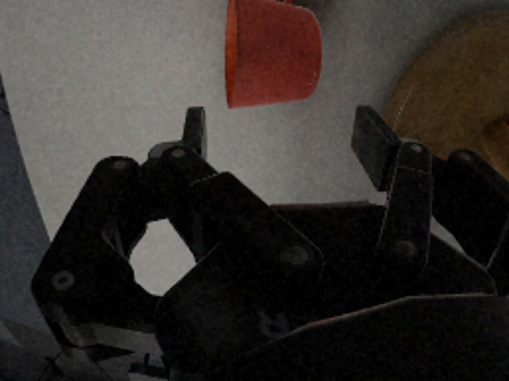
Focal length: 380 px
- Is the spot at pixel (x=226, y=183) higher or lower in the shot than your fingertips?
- The spot at pixel (x=226, y=183) is lower in the shot.
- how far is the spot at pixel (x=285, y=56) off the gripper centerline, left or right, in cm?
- 0.2 centimeters to the right, more or less.
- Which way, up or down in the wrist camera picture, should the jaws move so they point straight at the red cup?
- The gripper should go up.
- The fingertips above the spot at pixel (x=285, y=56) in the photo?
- No.
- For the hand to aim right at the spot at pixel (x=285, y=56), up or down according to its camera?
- Move the hand up.
